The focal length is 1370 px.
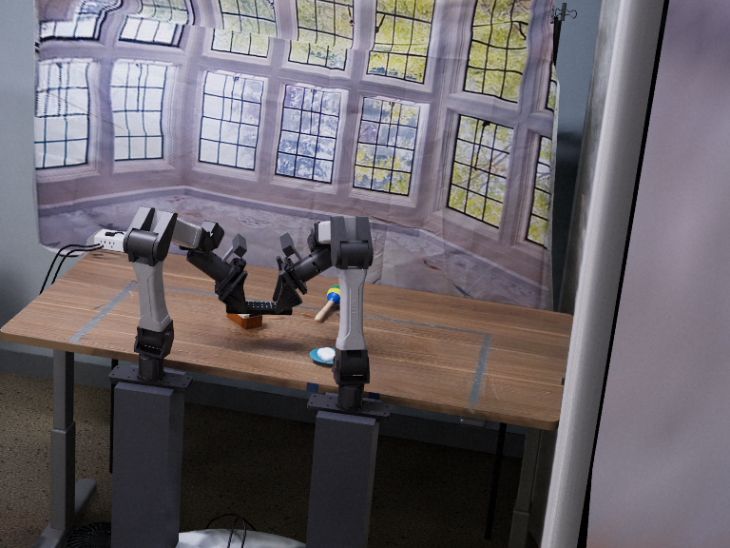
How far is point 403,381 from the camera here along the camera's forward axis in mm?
3493

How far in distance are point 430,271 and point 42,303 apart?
3.696 ft

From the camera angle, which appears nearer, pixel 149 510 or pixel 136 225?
pixel 136 225

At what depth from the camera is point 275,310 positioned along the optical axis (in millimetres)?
3548

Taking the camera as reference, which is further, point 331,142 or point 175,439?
point 331,142

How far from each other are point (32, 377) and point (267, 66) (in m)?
1.908

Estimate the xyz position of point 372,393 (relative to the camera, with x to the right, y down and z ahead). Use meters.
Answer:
(0.018, 0.298, 3.416)

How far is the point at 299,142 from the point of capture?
3994mm

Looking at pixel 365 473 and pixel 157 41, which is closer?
pixel 365 473

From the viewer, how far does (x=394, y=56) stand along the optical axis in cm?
388.3

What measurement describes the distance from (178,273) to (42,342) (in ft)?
1.985

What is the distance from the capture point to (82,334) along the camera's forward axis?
11.783 feet

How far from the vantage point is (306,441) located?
4943mm

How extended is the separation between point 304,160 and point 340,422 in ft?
3.348

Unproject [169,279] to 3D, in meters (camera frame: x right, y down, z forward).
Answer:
(-0.573, 0.015, 4.004)

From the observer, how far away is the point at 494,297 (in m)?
4.054

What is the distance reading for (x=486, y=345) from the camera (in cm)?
374.7
